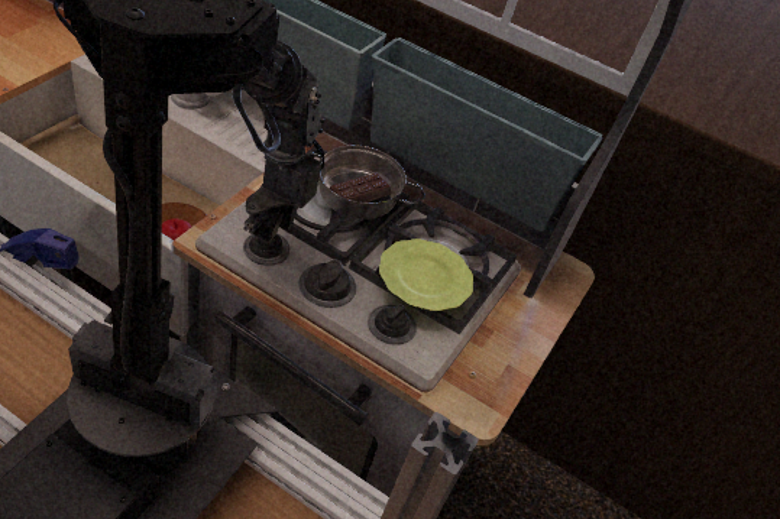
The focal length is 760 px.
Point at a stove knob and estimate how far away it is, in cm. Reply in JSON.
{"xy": [324, 288], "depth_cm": 75.6}
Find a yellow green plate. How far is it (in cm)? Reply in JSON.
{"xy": [410, 271], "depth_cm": 78.2}
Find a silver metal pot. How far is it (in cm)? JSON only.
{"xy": [369, 161], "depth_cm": 87.5}
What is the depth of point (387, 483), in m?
0.85
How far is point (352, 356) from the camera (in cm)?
73.9
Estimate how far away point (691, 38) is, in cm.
98.2
